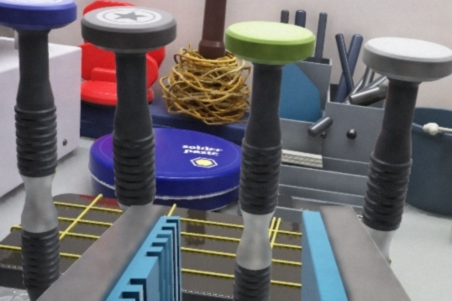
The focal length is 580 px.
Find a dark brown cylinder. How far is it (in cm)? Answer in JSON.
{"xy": [212, 31], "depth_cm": 41.4}
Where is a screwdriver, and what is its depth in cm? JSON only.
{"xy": [39, 118], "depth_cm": 13.9}
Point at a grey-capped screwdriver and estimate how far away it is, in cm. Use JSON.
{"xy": [133, 119], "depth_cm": 12.8}
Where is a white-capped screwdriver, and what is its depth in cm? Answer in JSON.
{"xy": [384, 176], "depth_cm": 13.2}
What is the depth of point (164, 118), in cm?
41.6
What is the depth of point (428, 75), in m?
0.118
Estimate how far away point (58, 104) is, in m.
0.358
